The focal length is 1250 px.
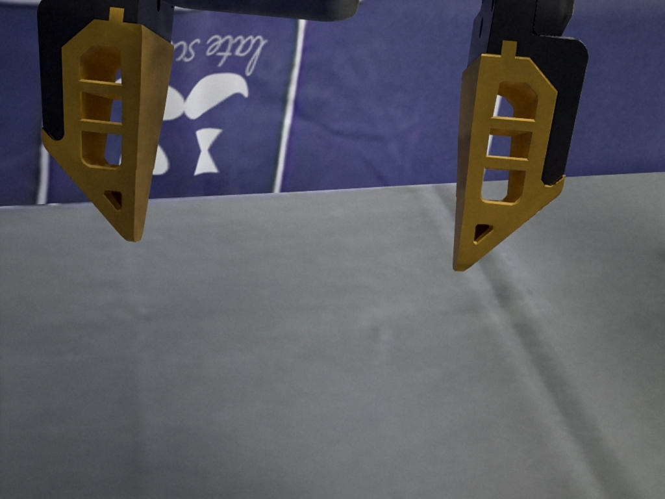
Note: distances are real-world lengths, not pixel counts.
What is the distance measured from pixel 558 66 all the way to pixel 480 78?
19 mm

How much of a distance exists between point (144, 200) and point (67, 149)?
30 millimetres

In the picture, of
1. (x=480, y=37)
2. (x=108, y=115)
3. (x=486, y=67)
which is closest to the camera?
(x=486, y=67)

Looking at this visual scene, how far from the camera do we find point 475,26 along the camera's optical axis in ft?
1.186

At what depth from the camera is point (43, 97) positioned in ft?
1.062

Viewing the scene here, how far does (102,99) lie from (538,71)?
0.401 feet

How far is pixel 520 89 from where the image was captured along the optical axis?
0.332 meters

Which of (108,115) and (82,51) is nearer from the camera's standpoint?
(82,51)

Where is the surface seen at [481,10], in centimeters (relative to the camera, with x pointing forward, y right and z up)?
(34.5, 4.1, 6.6)

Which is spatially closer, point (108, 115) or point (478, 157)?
point (478, 157)

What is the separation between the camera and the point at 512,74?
315 mm

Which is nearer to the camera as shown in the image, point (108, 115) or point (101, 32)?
point (101, 32)

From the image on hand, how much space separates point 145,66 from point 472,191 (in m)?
0.091

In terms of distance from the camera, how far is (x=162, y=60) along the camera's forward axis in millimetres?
351

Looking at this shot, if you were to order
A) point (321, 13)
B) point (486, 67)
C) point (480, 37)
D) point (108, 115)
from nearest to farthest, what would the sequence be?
point (321, 13) → point (486, 67) → point (480, 37) → point (108, 115)

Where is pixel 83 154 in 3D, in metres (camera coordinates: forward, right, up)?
(0.332, -0.066, 0.025)

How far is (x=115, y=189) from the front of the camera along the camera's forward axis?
0.334 m

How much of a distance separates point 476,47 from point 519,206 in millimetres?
48

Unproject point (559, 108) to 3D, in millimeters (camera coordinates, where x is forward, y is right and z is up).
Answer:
(318, 58, 36)

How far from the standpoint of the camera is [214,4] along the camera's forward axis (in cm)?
25.3

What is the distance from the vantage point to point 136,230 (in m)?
0.342

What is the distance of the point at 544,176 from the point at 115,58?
0.124 metres

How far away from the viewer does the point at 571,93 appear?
0.316m
